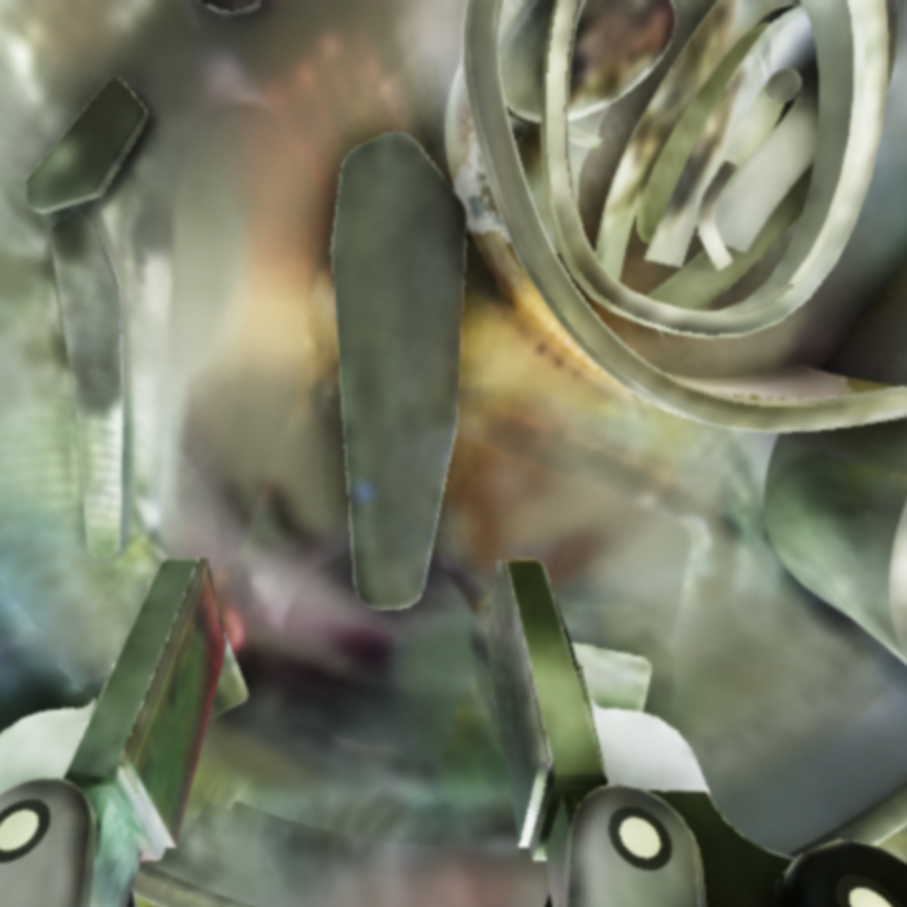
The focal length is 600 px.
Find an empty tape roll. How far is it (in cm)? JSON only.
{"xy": [838, 33], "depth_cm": 10.1}
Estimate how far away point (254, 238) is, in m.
0.139
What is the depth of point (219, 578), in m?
0.154
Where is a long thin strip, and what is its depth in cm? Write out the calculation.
Location: (104, 438)
Opposite edges: (79, 210), (119, 548)
Apparent span = √((119 - 79)² + (548 - 210)²) = 340 px
Real span ≈ 7.9 cm
Depth = focal length · real span / apparent span = 600 · 7.9 / 340 = 13.9 cm
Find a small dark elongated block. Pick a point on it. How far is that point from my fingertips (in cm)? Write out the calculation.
Where the fingertips would meet: pixel (354, 585), depth ≈ 10.5 cm
Small dark elongated block: pixel (68, 175), depth ≈ 12.9 cm
Ahead = object depth - fingertip depth = 12.9 - 10.5 = 2.4 cm
Right of the fingertips ≈ -6.3 cm
Down from the fingertips ≈ -8.3 cm
Distance = √(ahead² + right² + down²) = √(2.4² + (-6.3)² + (-8.3)²) = 10.7 cm
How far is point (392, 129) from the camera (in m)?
0.133
